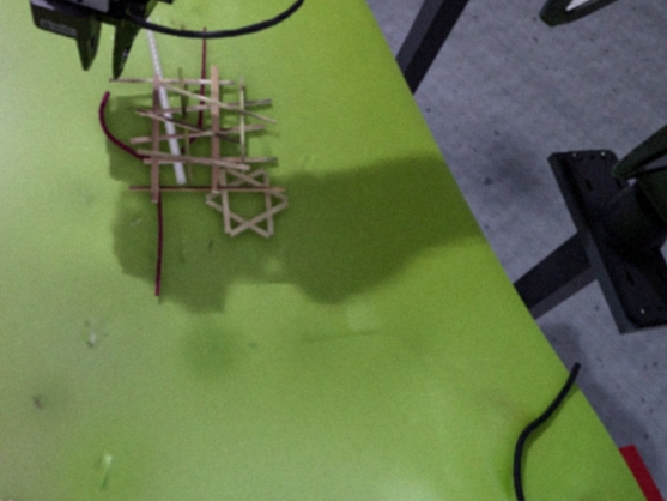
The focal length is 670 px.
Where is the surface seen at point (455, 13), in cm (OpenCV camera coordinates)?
(18.3, -35.5, 99.7)

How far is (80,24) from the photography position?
46.5 cm

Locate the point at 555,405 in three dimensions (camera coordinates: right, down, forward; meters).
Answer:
(0.197, 0.138, 0.595)

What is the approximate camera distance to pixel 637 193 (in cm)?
64.8

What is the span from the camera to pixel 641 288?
672mm

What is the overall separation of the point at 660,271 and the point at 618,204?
0.292ft

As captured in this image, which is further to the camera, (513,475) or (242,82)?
(242,82)

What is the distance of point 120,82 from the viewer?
61.7 cm

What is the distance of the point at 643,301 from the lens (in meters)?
0.67

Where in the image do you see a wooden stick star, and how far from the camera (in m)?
[225,205], 0.594 m

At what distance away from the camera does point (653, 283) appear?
679 millimetres

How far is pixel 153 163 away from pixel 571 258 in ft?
1.53

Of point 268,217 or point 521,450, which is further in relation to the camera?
point 268,217

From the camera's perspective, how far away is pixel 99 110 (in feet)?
1.98

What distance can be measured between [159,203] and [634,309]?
46.4 cm

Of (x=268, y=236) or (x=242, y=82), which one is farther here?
(x=242, y=82)

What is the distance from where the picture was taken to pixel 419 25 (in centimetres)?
103.8

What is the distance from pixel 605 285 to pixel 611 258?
0.094 ft
